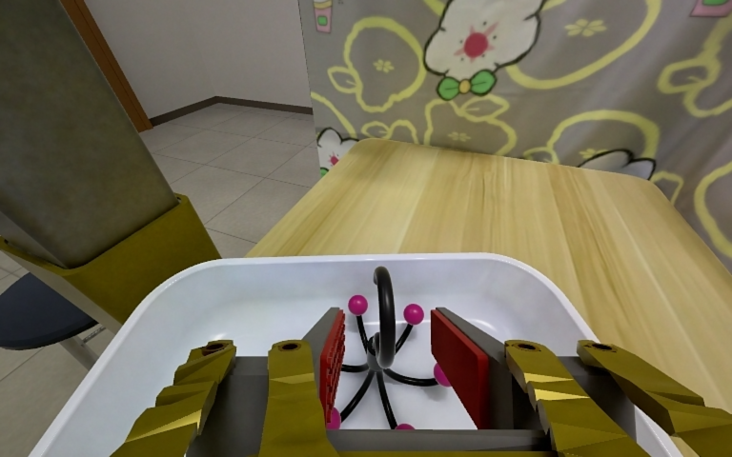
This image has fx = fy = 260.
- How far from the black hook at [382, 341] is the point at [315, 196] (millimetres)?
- 361 mm
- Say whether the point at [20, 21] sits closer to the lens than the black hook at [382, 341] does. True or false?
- false
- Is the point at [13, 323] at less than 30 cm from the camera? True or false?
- false
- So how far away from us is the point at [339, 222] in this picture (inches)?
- 16.0 in
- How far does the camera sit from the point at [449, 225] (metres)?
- 0.401 m
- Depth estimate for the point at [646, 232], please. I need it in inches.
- 15.2 in
